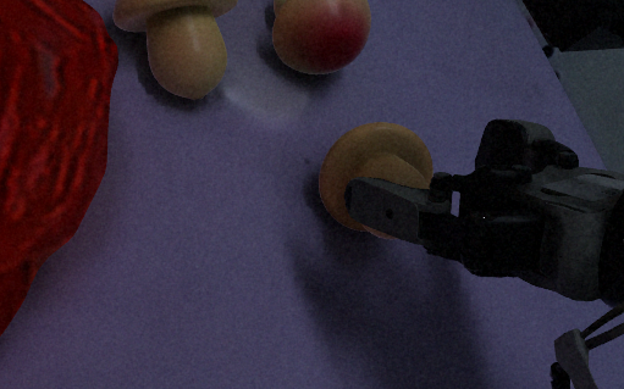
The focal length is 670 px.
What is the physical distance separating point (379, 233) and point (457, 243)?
0.274 ft

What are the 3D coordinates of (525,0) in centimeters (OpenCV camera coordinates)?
(8.1, -7.3, 24.3)

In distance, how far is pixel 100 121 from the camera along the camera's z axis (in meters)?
0.271

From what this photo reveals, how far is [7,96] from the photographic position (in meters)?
0.267

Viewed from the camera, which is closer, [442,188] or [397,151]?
[442,188]

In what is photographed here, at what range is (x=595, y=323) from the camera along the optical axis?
0.230 metres

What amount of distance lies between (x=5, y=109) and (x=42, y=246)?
0.056 meters

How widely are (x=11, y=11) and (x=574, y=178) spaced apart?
250 mm

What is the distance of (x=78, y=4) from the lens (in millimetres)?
286

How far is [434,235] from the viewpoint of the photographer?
11.18 inches

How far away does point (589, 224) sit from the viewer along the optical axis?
25.3 centimetres

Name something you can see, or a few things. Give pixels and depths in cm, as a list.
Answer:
- mushroom (195, 57): 34.7 cm

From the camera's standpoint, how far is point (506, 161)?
1.201 feet

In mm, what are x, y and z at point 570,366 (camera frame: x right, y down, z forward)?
(91, 59, 237)

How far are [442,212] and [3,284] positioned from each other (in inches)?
6.81

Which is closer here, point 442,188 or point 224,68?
point 442,188

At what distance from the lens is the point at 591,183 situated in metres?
0.289
